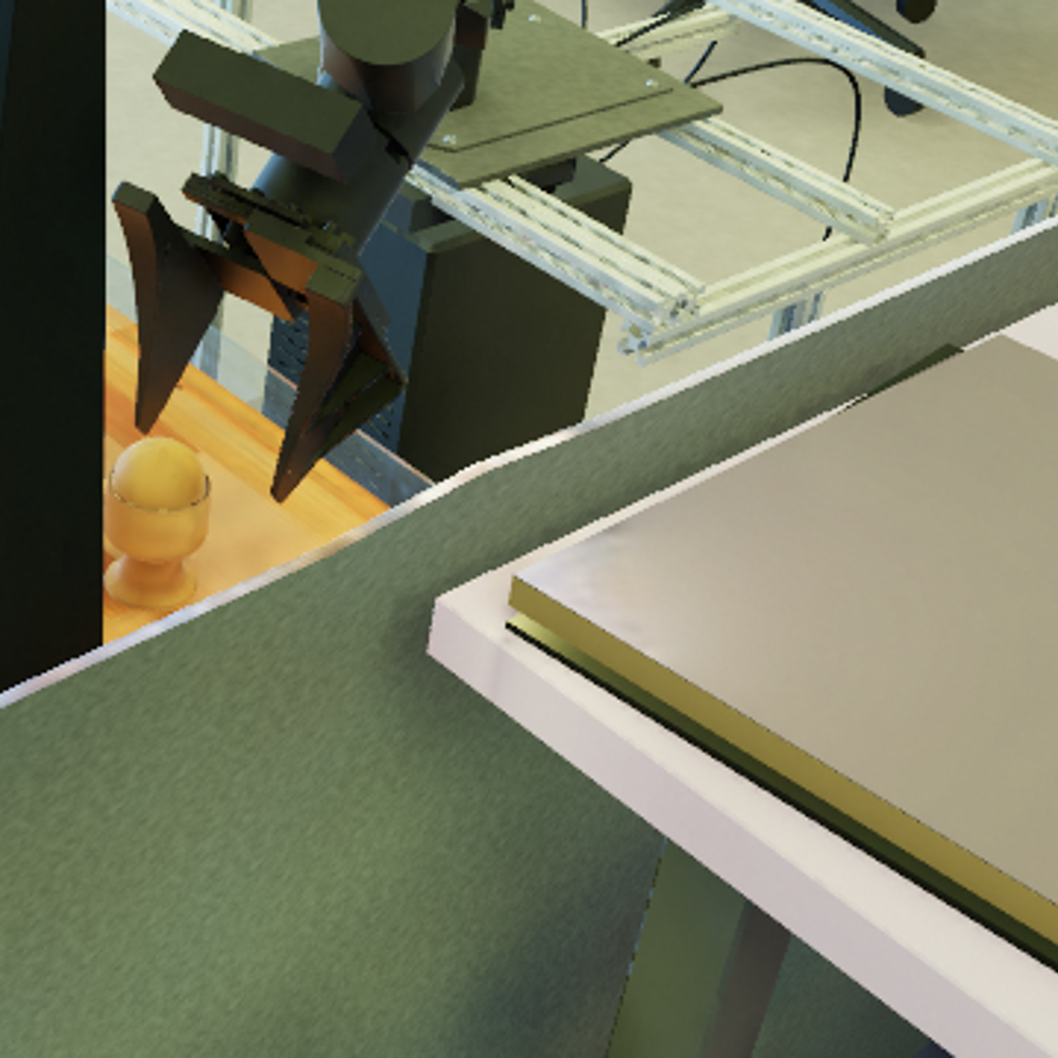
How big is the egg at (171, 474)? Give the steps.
Actual size ≈ 4.1 cm
Endpoints: (112, 474), (205, 474)
Size in pixels = 205 - 112 = 93 px
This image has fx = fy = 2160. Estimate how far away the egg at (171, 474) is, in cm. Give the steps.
Depth = focal length · actual size / size in pixels = 2160 · 4.1 / 93 = 95.2 cm
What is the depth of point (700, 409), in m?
0.854
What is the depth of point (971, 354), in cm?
88.7
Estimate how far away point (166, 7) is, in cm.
138.8
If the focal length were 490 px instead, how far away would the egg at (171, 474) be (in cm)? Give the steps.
Depth = focal length · actual size / size in pixels = 490 · 4.1 / 93 = 21.6 cm
